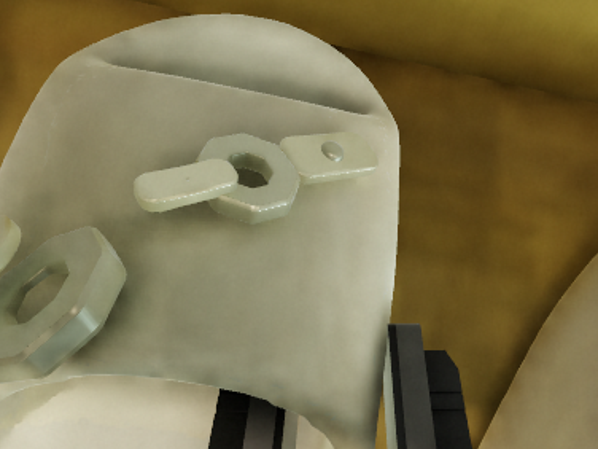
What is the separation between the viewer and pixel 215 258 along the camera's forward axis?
113 mm

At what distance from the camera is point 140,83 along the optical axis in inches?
5.92

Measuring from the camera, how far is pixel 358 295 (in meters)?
0.119

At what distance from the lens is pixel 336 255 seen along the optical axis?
0.400 feet

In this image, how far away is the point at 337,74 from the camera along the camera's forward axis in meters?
0.179

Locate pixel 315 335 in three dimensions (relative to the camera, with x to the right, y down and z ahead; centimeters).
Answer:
(0.3, 1.9, 10.6)

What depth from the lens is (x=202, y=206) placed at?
0.122 m

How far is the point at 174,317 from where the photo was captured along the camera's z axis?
10.3 cm

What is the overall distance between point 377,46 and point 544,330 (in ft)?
0.439

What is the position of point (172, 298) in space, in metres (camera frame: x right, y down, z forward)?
(-0.021, 0.013, 0.105)

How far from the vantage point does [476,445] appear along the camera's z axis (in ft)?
0.705

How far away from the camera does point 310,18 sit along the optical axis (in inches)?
10.31

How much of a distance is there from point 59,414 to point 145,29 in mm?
101

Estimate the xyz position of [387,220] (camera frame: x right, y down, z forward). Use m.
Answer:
(0.020, 0.000, 0.142)

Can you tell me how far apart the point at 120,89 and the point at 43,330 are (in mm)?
70

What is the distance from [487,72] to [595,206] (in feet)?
0.239
